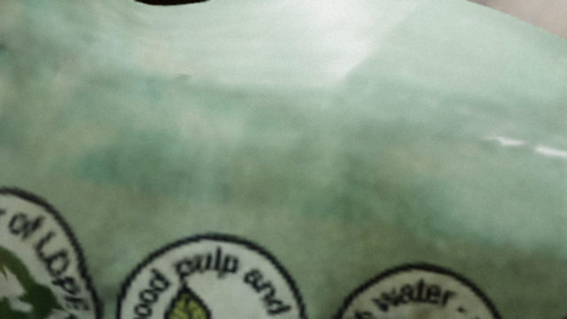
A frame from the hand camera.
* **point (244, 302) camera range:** 4.6 centimeters
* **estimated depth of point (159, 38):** 4.6 centimeters
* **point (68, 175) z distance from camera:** 4.7 centimeters
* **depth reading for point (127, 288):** 4.6 centimeters
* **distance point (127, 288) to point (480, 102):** 2.9 centimeters
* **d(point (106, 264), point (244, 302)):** 1.0 centimeters
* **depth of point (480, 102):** 4.5 centimeters
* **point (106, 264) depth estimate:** 4.6 centimeters
